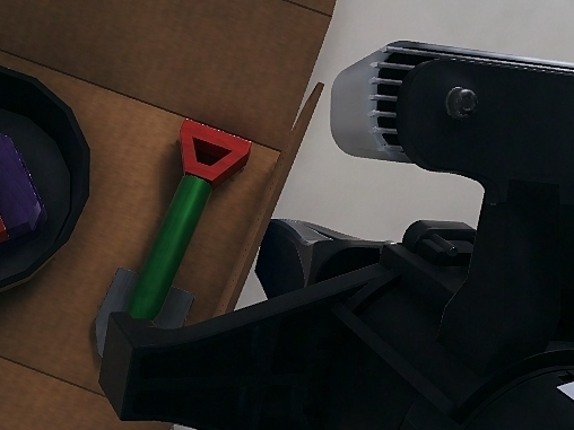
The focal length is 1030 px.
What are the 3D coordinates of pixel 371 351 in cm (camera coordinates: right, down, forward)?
(2.1, 3.3, 25.2)

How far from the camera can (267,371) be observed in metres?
0.26

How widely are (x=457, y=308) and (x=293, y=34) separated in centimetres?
23.6

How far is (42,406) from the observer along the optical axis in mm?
388

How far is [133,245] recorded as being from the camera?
1.385 ft

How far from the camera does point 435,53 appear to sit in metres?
0.21

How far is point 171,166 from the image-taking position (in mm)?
437

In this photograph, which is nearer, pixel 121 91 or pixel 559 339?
pixel 559 339

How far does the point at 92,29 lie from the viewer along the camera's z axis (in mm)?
449

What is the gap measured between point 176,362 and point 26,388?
0.17 metres

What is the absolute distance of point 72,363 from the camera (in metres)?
0.40

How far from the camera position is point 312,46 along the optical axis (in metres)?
0.44

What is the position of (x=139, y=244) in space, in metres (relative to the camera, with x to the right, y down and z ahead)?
(-0.060, 0.012, 0.423)

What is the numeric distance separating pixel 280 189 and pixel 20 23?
0.17m

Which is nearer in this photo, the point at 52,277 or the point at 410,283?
the point at 410,283

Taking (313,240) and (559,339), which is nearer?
(559,339)

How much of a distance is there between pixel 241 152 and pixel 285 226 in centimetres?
10.2
